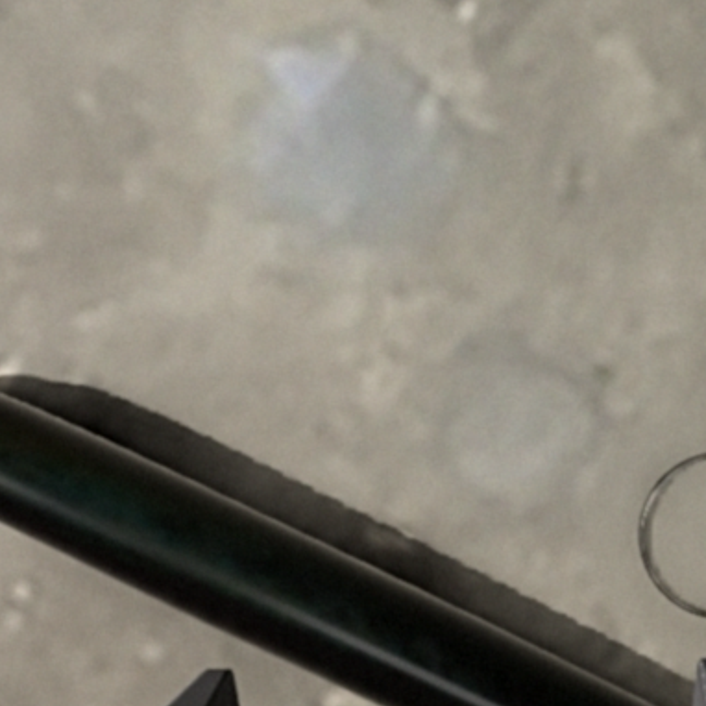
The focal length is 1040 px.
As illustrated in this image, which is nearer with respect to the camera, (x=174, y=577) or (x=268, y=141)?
(x=174, y=577)

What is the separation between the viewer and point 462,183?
231 mm

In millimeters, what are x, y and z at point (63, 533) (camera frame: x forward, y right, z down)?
(195, -53, 33)

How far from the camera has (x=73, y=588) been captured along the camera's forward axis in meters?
0.236

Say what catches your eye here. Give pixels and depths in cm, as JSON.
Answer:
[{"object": "black bicycle fork", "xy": [82, 483], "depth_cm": 19.6}]

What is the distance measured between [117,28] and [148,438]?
0.092m

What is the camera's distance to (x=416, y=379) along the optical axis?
0.231 m

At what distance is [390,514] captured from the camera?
230 millimetres

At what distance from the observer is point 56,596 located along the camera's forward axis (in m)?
0.237

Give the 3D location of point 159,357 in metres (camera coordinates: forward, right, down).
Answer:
(0.236, -0.043, 0.001)

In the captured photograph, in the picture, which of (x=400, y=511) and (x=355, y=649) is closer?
(x=355, y=649)

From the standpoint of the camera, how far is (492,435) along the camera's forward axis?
9.01 inches

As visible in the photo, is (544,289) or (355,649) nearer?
(355,649)

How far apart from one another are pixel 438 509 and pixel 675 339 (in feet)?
0.213

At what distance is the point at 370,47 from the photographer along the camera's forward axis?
234 mm

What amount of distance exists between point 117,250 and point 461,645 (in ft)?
0.378

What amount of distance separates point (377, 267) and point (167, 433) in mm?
60

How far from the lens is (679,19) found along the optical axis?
0.228m
